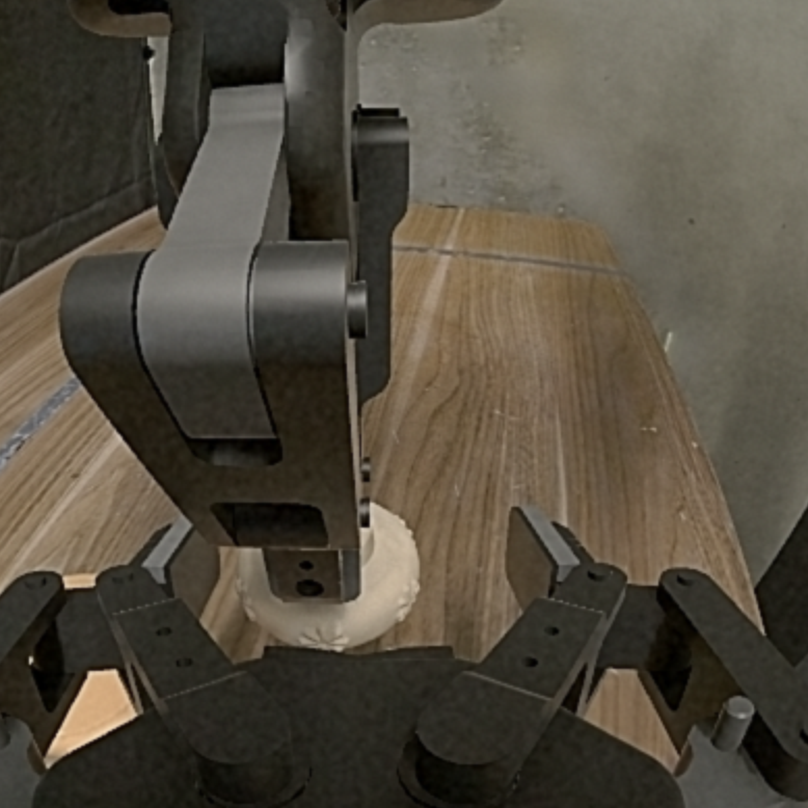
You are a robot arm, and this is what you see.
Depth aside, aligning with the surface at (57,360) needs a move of 10.7 inches to the left and 0.6 inches up.
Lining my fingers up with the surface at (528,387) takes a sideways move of 4.7 inches to the right.
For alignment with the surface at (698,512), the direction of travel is right.
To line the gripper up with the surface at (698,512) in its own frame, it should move 7.8 inches to the right and 2.2 inches down.
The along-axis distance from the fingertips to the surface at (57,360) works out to 11.5 inches.
